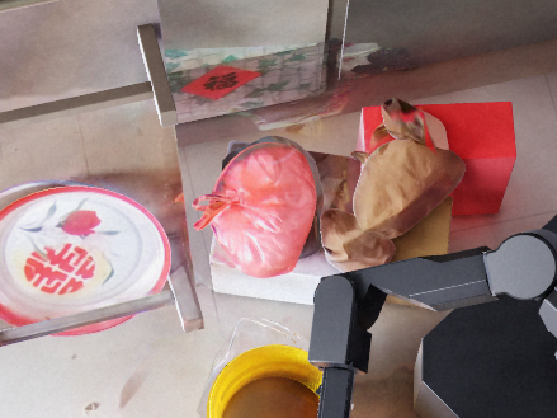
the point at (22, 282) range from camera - 4.6 m
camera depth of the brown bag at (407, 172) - 4.5 m
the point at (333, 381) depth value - 4.2 m
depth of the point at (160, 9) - 4.3 m
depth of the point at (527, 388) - 4.5 m
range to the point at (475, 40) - 4.7 m
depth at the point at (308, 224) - 4.6 m
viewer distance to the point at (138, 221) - 4.5 m
